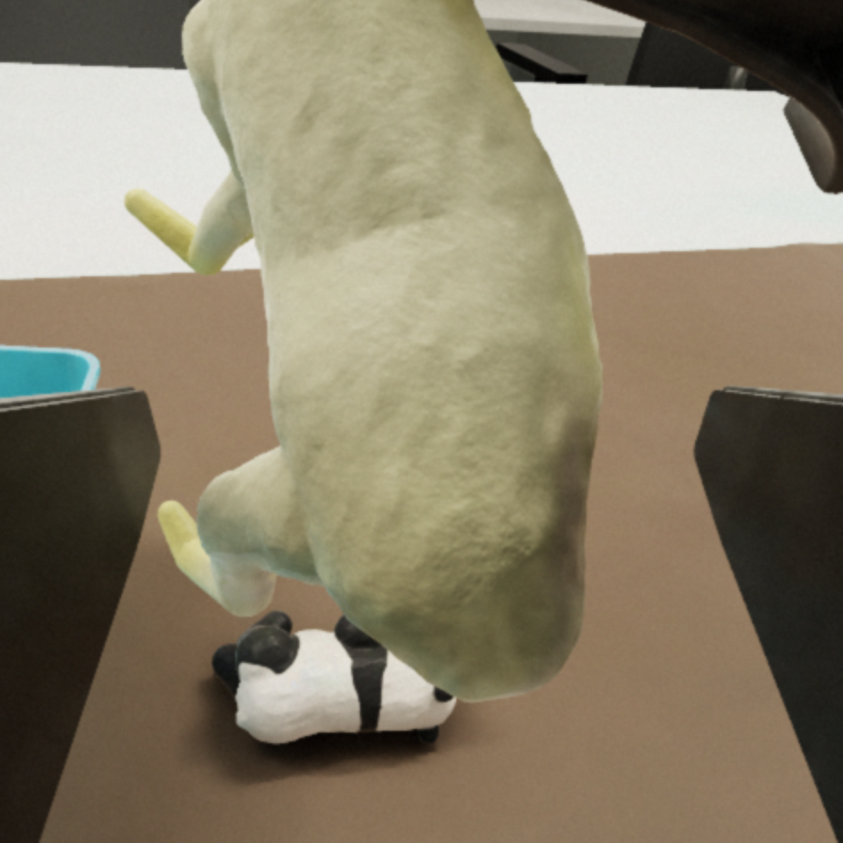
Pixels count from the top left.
To center on the spot at pixel (507, 740), the arm must translate right.
Relative to the jaws, the side-to-side position of the spot at pixel (647, 692) is 10.5 cm right.
Measured along the approach axis, the fingertips are short of the spot at pixel (647, 692) by 11.9 cm.
Measured along the approach axis, the fingertips are short of the spot at pixel (507, 740) by 9.1 cm.
